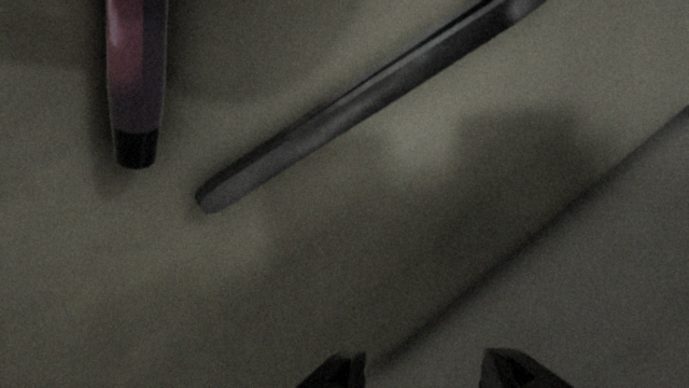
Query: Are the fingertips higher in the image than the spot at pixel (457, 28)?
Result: Nope
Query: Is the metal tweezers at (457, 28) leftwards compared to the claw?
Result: Nope
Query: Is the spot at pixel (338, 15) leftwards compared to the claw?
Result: Yep
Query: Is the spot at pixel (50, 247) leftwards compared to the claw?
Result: Yep
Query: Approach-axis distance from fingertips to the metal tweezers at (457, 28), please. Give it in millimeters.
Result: 86 mm
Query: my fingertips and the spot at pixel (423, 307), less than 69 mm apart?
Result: Nope
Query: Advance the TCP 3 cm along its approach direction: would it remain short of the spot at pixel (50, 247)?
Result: Yep
